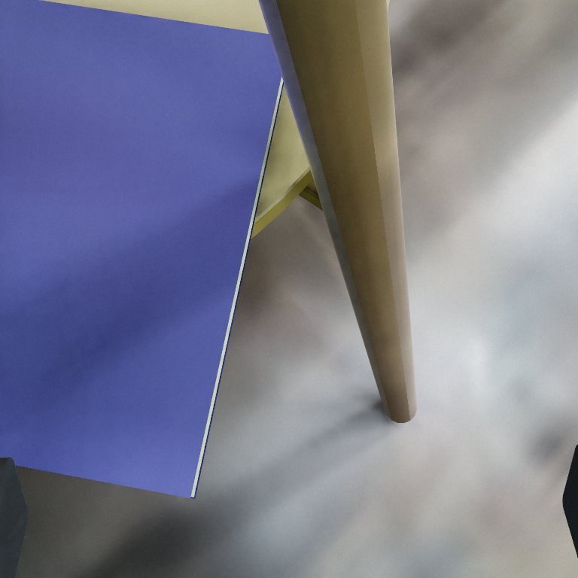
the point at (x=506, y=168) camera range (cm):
59.5
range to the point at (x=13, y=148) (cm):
26.8
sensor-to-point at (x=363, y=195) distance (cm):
24.9
